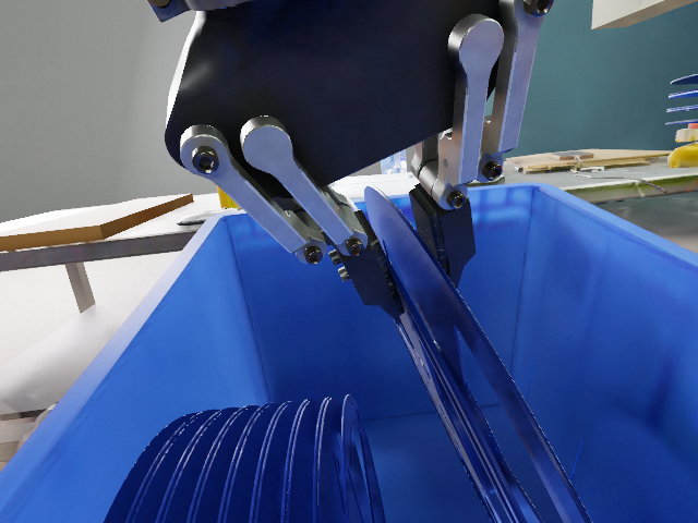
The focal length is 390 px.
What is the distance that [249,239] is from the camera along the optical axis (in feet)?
1.854

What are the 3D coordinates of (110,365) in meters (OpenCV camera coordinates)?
(-0.161, 0.070, 0.264)

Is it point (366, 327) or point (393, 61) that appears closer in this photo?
point (393, 61)

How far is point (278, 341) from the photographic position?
0.634 meters

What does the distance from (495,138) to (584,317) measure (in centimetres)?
44.7

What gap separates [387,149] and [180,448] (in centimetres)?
29.2

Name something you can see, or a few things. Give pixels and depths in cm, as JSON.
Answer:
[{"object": "flat cardboard box", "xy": [106, 224], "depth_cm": 66.0}, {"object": "brown cardboard sheets", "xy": [630, 159], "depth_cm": 88.2}]

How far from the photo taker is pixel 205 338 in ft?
1.397

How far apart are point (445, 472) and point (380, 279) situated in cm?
56.9

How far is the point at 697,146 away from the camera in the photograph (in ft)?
2.485

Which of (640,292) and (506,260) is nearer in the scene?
(640,292)

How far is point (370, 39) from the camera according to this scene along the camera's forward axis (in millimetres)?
83

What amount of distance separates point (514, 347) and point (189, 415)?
0.522 metres

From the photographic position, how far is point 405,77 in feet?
0.299

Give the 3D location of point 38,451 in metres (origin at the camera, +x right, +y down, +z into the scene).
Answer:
(-0.162, 0.099, 0.204)

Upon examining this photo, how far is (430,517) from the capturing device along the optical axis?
53.7 centimetres

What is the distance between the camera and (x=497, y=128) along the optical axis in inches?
4.07

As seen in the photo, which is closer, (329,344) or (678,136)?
(329,344)
